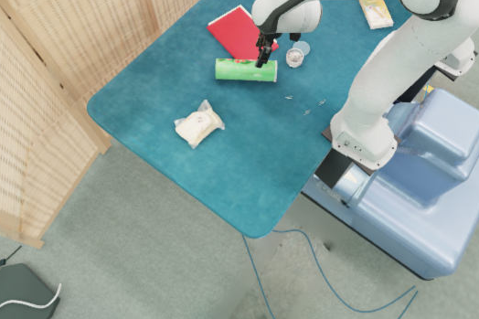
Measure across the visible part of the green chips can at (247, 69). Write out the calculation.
Physical size ≈ 19.1 cm
Edges: (215, 68), (275, 70)
Size in pixels = sqrt((275 - 215)^2 + (70 - 68)^2) = 60 px
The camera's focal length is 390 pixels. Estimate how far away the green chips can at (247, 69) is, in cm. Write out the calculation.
Depth = focal length * physical size / size in pixels = 390 * 19.1 / 60 = 124.2 cm
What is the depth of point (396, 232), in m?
1.508
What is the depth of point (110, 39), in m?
1.496
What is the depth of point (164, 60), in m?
1.337
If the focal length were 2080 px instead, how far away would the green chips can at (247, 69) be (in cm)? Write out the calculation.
Depth = focal length * physical size / size in pixels = 2080 * 19.1 / 60 = 662.1 cm
